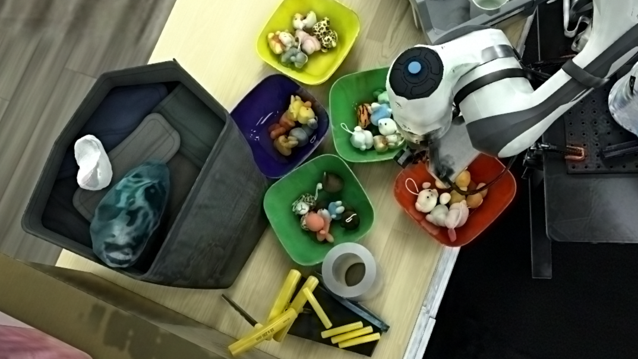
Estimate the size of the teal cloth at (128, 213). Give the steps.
Real size ≈ 19.9 cm
Edge pixels: (101, 259), (161, 161)
Size in the image = √((161 - 101)² + (259 - 161)²) = 115 px
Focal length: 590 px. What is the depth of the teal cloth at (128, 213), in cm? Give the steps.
Distance = focal length · real size / size in the image = 590 · 19.9 / 115 = 102.1 cm
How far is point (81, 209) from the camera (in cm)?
109.2
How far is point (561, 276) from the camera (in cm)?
197.8
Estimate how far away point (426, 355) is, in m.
2.01
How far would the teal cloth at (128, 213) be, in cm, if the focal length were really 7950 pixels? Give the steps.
Distance = focal length · real size / size in the image = 7950 · 19.9 / 115 = 1375.7 cm
